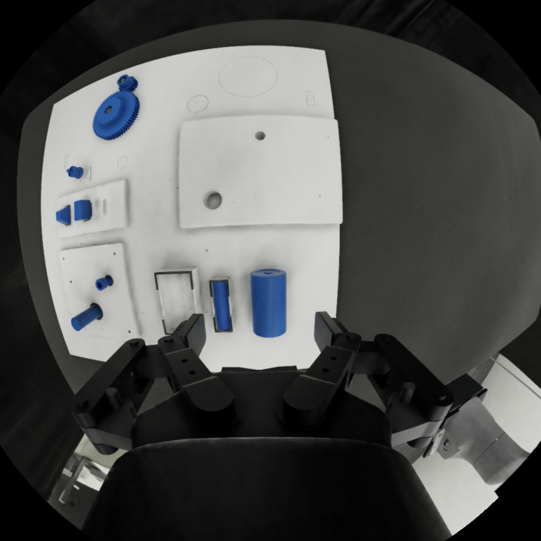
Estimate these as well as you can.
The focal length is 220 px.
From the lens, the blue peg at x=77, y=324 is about 7 inches away.
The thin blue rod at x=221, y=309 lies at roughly 8 inches from the camera.
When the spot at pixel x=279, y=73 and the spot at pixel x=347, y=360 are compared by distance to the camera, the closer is the spot at pixel x=347, y=360.
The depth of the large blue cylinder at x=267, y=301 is 7 inches.
